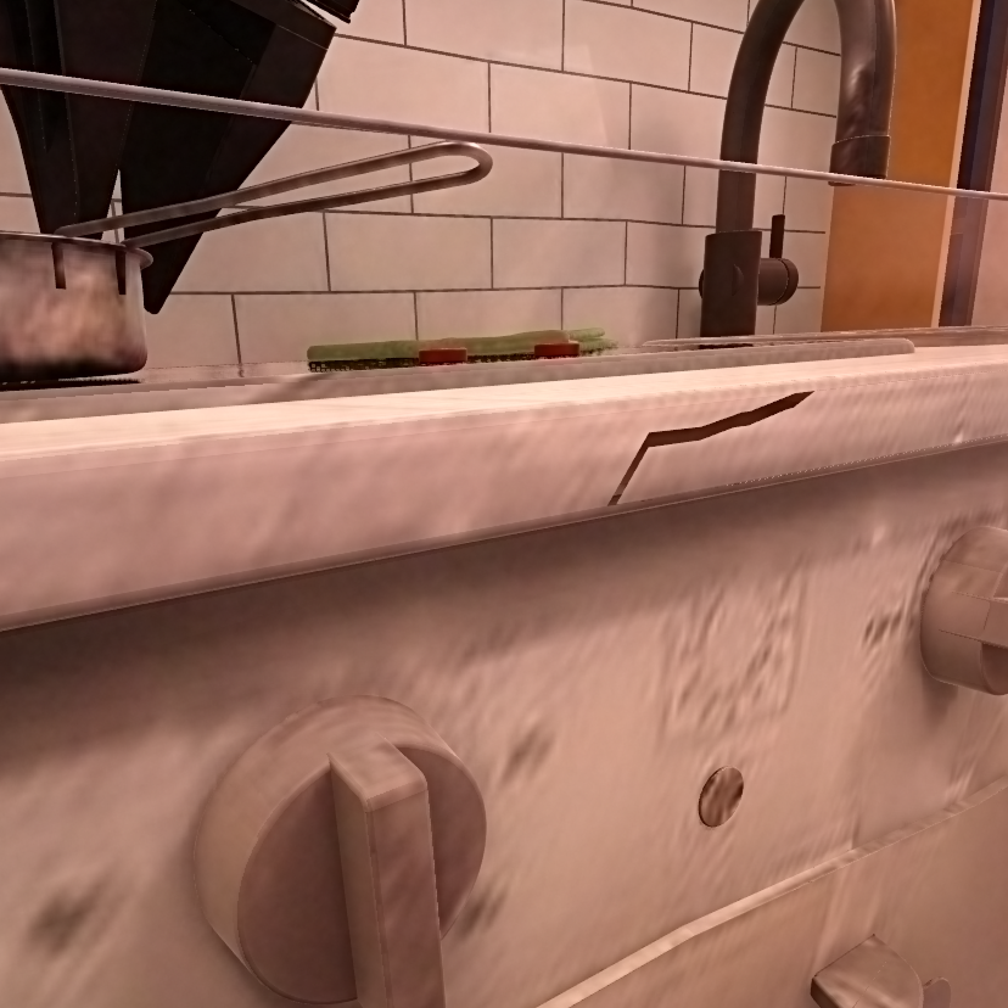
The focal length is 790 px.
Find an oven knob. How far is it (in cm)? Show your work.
Pixel: (326, 843)
Endpoints: (301, 1003), (376, 695)
Apparent size = √((376 − 301)² + (1003 − 695)²) = 317 px
Real size ≈ 4.2 cm
Depth = focal length × real size / apparent size = 790 × 4.2 / 317 = 10.5 cm
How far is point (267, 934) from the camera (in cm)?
10.0
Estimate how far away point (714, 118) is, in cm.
48.9
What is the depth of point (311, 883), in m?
0.102
